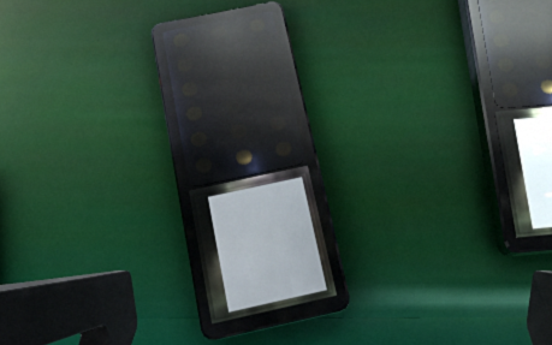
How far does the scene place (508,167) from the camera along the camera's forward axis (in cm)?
19.1

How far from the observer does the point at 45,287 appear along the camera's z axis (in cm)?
9.0

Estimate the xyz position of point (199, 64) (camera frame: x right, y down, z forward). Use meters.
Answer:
(-0.029, -0.041, 0.216)

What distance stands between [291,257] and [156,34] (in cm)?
10.3

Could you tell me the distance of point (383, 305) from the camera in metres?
0.193

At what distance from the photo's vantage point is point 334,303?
0.603 ft

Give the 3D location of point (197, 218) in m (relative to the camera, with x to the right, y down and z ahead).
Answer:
(-0.028, 0.017, 0.198)

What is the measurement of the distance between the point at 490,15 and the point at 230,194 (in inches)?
4.87

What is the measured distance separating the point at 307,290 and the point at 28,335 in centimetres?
11.3

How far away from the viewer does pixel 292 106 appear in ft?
0.679

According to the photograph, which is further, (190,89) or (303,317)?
(190,89)

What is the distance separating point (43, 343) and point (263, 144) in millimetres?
125

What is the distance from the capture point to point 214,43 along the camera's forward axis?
0.714ft

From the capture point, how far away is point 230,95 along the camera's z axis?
0.211 meters

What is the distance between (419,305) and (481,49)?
10.2 centimetres

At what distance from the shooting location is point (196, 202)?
7.85 inches

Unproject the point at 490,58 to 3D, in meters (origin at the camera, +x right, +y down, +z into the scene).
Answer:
(0.083, -0.044, 0.205)

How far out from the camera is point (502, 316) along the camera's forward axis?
18.8cm

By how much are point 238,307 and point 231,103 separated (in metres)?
0.076
